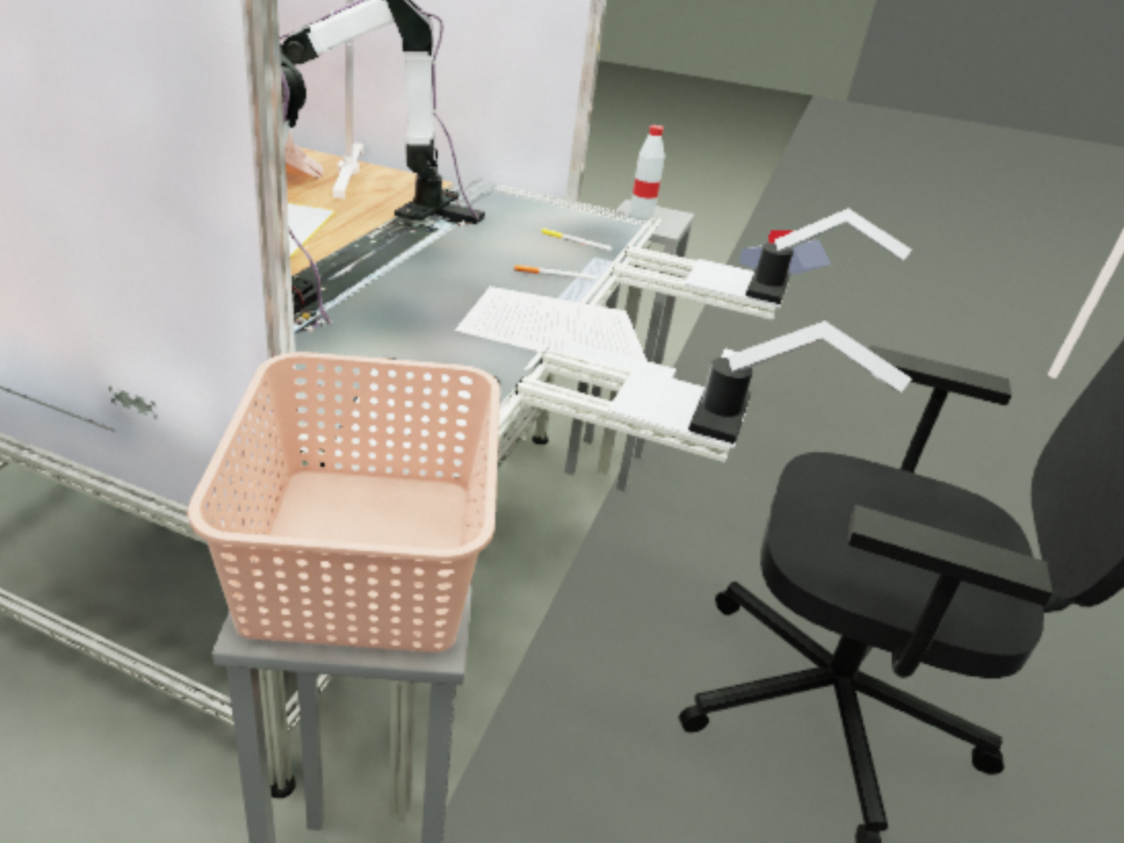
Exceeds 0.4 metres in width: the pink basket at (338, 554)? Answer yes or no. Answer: No
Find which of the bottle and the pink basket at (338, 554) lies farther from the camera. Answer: The bottle
